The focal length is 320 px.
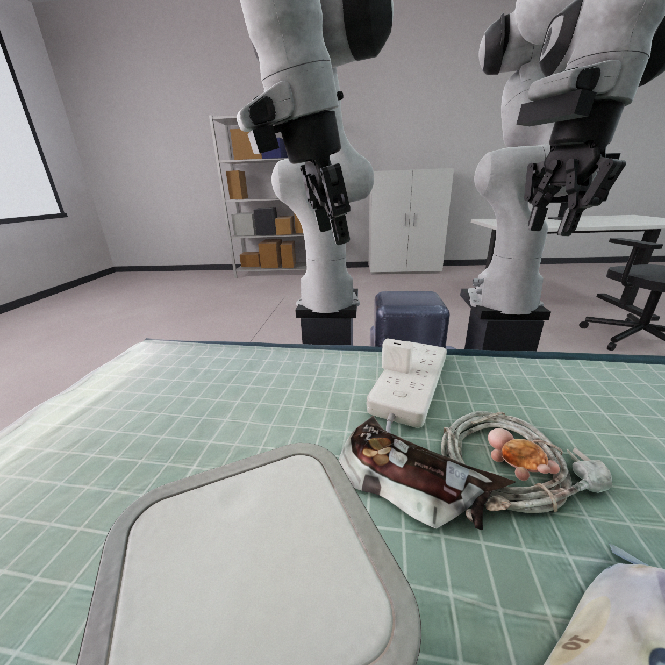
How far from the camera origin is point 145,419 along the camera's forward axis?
1.683ft

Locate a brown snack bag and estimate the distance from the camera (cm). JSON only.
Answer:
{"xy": [389, 467], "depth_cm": 38.2}

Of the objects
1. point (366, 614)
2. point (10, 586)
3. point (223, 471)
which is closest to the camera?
point (366, 614)

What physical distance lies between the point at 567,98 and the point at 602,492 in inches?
18.90

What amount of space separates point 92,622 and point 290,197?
778mm

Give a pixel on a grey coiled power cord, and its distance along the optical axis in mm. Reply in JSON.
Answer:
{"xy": [597, 474], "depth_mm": 369}

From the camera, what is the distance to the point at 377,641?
0.14m

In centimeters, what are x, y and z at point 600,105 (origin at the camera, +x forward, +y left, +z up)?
(41.3, -34.9, 29.7)

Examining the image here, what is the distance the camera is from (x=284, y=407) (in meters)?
0.53

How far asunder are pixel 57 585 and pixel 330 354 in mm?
508

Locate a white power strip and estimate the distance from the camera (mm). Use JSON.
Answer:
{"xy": [407, 407], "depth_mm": 474}

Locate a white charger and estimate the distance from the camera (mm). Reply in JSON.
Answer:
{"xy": [394, 354], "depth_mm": 552}

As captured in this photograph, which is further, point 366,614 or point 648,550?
point 648,550

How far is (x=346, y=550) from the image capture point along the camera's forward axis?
16.9 cm

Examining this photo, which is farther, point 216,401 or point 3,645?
point 216,401

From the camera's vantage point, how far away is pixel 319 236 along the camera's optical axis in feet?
2.63

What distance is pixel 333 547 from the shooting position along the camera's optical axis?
0.17 metres

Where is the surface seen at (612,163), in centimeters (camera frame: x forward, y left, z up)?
(41.3, -36.3, 22.1)

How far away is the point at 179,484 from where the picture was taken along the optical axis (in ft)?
0.69

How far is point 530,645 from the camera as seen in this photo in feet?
0.83

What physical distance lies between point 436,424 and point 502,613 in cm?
23.2
